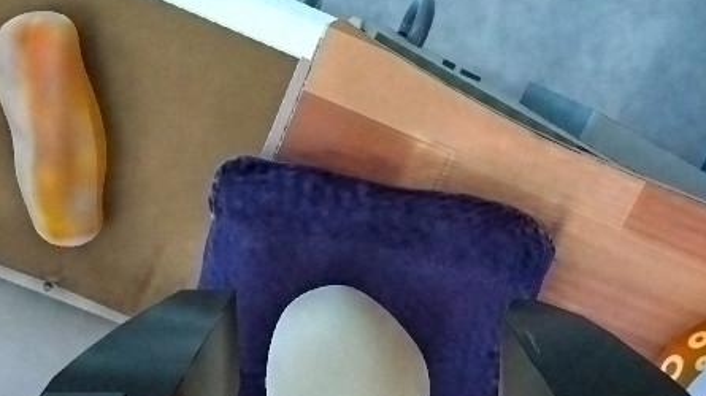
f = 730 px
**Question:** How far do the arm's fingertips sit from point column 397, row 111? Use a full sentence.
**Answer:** Point column 397, row 111 is located 0.098 m from the end effector's fingertips.

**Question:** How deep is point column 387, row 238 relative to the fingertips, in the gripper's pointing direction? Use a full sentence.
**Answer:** For the fingertips to be even with point column 387, row 238, the arm must advance 0.084 m.

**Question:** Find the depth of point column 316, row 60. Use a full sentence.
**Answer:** The camera is separated from point column 316, row 60 by 0.215 m.

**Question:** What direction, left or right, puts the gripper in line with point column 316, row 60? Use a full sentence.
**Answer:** The lateral correction needed for point column 316, row 60 is to the left.

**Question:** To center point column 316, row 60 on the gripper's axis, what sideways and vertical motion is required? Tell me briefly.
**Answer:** Go 0.013 m to the left and 0.052 m up.

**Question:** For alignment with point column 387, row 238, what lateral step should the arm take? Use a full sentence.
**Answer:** Laterally, point column 387, row 238 lies away from the gripper tips by 0.008 m to the right.

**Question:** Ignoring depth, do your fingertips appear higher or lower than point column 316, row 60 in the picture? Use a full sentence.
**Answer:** In the picture, the fingertips appear lower than point column 316, row 60.

